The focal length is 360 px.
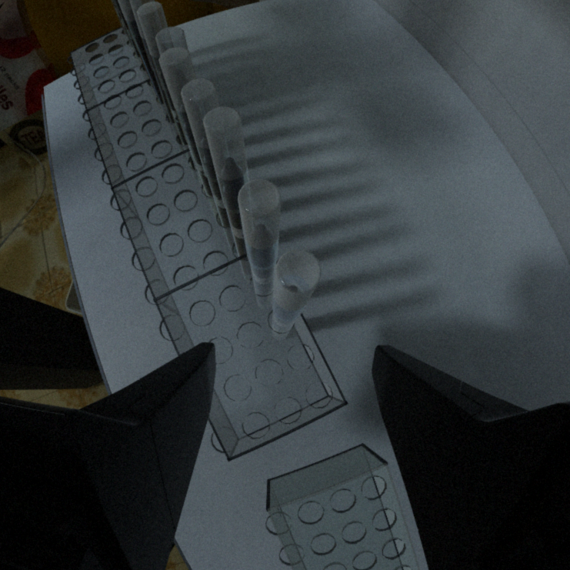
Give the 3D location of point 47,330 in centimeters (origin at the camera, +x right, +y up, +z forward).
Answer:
(-45.7, -8.5, 58.1)

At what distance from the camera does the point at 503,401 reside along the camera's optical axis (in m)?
0.065

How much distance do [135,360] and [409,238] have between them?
7.37 inches

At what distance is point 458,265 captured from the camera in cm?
22.0

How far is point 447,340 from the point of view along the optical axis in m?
0.208

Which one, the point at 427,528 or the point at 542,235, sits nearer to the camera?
the point at 427,528

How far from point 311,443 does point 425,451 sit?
5.07 inches

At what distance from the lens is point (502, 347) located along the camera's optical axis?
0.683ft

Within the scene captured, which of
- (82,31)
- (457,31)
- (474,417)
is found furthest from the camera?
(82,31)

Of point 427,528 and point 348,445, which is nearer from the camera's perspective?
point 427,528

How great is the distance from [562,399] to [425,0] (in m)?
0.341

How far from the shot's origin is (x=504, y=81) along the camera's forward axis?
0.212 m

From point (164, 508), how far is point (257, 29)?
345 mm

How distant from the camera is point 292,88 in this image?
0.249 metres

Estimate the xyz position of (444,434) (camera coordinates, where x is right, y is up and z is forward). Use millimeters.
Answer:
(35, -32, 68)

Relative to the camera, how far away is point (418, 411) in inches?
3.13

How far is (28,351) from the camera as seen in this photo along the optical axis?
49.2cm
